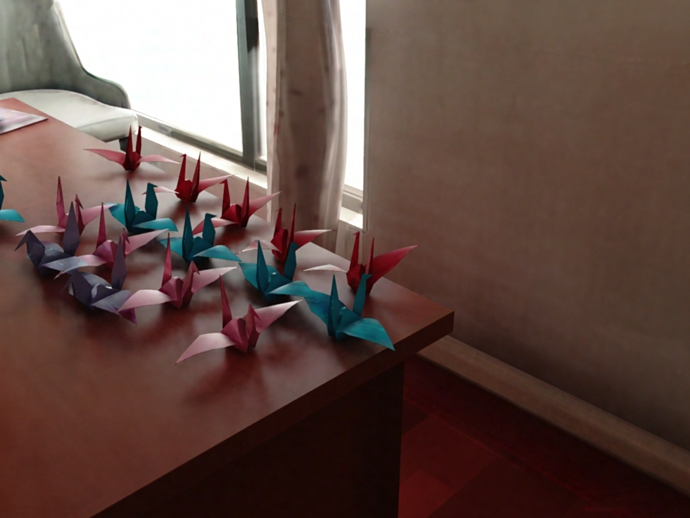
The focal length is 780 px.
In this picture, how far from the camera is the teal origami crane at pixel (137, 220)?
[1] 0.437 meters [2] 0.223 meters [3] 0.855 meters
[3] 0.855 meters
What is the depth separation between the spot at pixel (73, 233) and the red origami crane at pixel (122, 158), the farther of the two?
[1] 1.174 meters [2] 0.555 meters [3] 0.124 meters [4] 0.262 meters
[4] 0.262 meters
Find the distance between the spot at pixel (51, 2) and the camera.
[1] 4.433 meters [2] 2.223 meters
[2] 2.223 meters
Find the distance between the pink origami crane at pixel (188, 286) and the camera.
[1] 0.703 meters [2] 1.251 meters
[1] 0.703 meters
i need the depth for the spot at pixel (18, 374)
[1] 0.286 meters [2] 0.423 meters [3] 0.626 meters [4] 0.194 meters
[3] 0.626 meters
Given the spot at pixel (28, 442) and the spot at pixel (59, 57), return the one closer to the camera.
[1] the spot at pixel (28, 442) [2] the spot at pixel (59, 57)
[1] the spot at pixel (28, 442)
